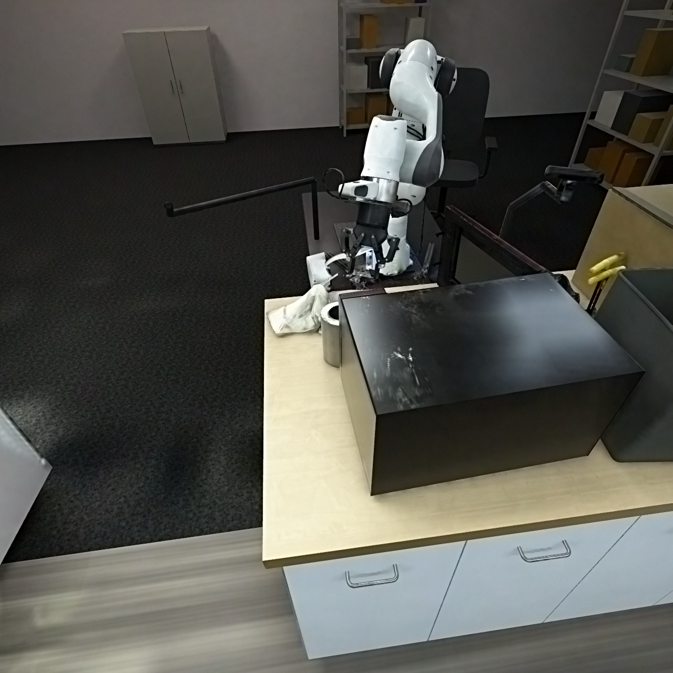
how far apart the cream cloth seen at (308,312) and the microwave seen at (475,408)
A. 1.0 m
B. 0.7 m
B
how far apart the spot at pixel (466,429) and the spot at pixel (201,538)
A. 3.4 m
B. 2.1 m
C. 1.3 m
C
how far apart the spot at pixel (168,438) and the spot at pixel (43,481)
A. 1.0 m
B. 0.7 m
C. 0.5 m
C
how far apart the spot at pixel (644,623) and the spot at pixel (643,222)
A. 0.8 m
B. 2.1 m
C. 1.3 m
C
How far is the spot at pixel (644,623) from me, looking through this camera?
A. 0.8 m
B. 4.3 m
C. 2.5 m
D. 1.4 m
D
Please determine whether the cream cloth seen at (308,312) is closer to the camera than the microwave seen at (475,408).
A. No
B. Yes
A
